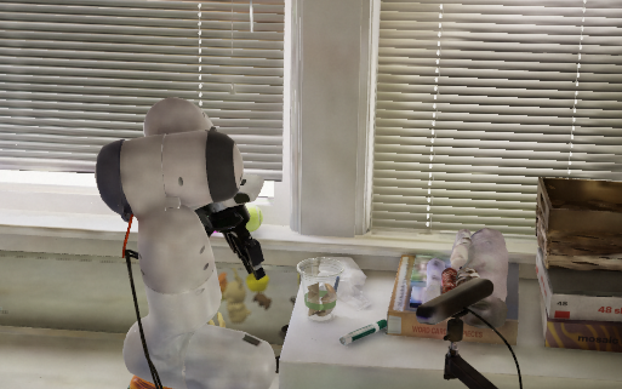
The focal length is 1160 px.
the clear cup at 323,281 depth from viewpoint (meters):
2.3
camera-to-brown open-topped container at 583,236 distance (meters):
2.3
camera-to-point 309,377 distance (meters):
2.2
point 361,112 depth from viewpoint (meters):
2.5
